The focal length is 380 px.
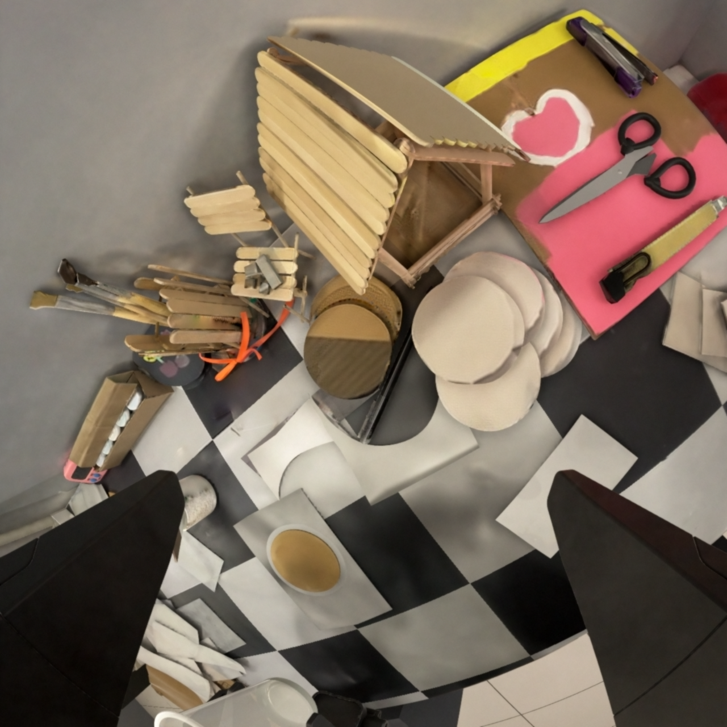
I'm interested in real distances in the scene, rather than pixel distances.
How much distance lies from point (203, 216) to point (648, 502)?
42.0 centimetres

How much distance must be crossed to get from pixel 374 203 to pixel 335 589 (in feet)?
1.167

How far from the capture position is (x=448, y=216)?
10.85 inches

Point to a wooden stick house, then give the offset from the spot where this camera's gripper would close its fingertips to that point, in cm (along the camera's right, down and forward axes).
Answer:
(375,220), offset (0.5, -9.6, 8.9)

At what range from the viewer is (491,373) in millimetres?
251

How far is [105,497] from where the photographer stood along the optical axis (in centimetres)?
44.2

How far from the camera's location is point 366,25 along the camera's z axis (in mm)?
171

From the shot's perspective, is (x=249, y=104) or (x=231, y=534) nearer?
(x=249, y=104)

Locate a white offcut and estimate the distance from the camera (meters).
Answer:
(443, 447), 0.295 meters

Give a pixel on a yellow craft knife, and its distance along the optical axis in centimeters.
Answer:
(623, 277), 22.3 centimeters

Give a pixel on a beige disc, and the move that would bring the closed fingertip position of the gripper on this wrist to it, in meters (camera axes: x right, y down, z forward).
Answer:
[480, 347], offset (0.081, -0.040, 0.178)

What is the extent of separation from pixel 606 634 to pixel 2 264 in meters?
0.299

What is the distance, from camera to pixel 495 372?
250mm

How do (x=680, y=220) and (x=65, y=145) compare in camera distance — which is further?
(x=680, y=220)

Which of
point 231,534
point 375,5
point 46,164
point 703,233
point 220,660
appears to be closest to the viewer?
point 46,164

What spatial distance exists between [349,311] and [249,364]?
0.390 feet

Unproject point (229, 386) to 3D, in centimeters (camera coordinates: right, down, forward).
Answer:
(-13.3, 2.3, 35.5)

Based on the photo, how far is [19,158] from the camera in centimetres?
10.7

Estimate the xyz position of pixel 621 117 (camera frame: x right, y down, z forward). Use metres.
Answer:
(0.218, -0.207, 0.215)

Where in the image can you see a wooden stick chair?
(212, 213)

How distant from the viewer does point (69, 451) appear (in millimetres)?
395

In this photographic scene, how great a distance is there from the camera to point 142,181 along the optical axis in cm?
18.4

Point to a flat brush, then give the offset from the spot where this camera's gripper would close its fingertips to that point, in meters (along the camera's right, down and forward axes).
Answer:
[67,302], offset (-0.207, -0.072, 0.127)
